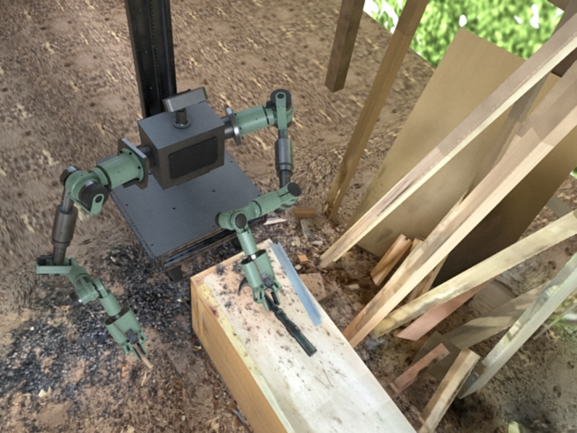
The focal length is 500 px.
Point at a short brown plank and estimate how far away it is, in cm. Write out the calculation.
Pixel: (391, 261)
Edge pixels: (373, 280), (406, 237)
Size in the image = sqrt((406 - 373)^2 + (280 - 237)^2) = 54 px
Real size: about 25.5 cm
Depth = focal length * real size / size in the image = 500 * 25.5 / 54 = 236.1 cm
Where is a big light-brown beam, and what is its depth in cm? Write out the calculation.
Pixel: (469, 210)
Edge pixels: (457, 206), (476, 224)
Size in the image = sqrt((476 - 457)^2 + (224 - 206)^2) = 26 px
Real size: about 8.0 cm
Depth = focal length * real size / size in the image = 500 * 8.0 / 26 = 153.8 cm
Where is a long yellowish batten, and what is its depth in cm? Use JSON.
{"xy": [461, 284], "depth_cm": 189.1}
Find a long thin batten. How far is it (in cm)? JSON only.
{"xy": [545, 49], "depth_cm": 164.5}
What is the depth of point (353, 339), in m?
2.044
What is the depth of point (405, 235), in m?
2.403
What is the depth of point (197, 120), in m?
1.858
